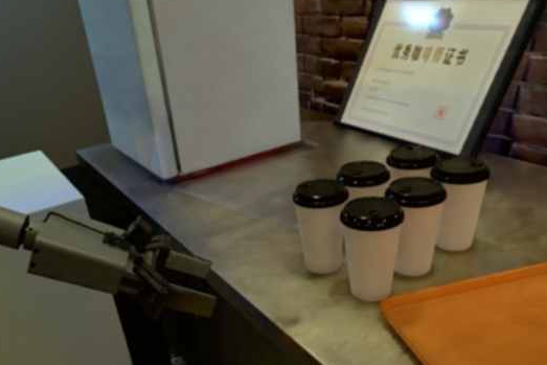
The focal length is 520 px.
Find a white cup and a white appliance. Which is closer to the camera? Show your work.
White cup: pixel (378, 252), depth ≈ 74.3 cm
White appliance: pixel (229, 71), depth ≈ 131.8 cm
Comparison: 74.3 < 131.8
Closer: white cup
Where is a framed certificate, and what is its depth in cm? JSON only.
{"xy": [453, 100], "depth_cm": 127.9}
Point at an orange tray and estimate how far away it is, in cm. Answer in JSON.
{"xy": [478, 323], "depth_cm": 71.6}
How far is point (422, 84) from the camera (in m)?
1.37
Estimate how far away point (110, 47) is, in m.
1.36
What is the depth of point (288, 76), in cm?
140.7
